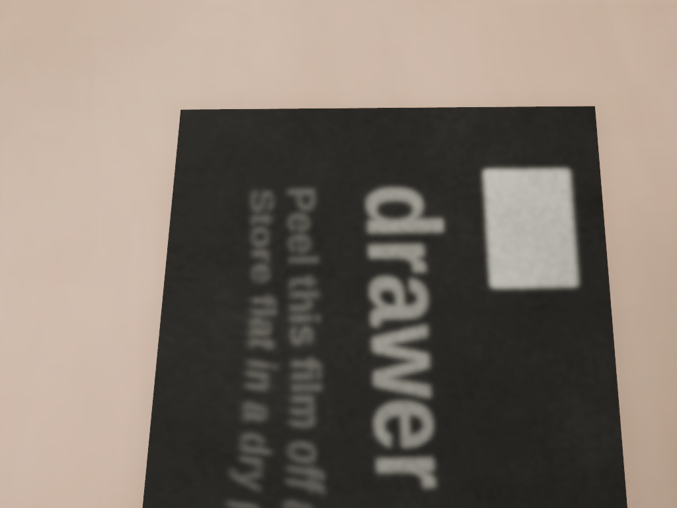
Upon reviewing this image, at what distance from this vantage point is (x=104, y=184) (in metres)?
0.121

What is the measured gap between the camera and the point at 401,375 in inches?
2.60

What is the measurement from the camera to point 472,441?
0.065 meters

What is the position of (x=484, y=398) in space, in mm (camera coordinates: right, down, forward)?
(18, 18, 66)

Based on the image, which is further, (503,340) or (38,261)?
(38,261)

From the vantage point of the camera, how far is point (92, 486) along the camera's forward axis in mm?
113

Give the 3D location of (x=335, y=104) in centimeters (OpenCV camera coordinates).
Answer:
(-0.1, -3.4, 12.4)

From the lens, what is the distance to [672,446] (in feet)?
0.380

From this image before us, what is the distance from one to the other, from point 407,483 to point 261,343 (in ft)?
0.080

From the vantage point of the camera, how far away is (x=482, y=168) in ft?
0.226

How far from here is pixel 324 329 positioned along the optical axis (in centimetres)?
6.6

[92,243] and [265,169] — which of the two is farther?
[92,243]

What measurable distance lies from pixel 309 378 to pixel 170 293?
20mm

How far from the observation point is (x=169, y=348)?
0.066 m

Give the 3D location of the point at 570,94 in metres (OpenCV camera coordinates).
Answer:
(0.054, -0.037, 0.125)

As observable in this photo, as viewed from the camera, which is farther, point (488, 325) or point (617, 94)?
point (617, 94)

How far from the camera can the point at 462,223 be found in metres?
0.068

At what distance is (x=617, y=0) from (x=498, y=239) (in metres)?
0.096

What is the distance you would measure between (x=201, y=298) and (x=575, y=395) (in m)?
0.048

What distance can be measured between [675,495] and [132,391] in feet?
0.387
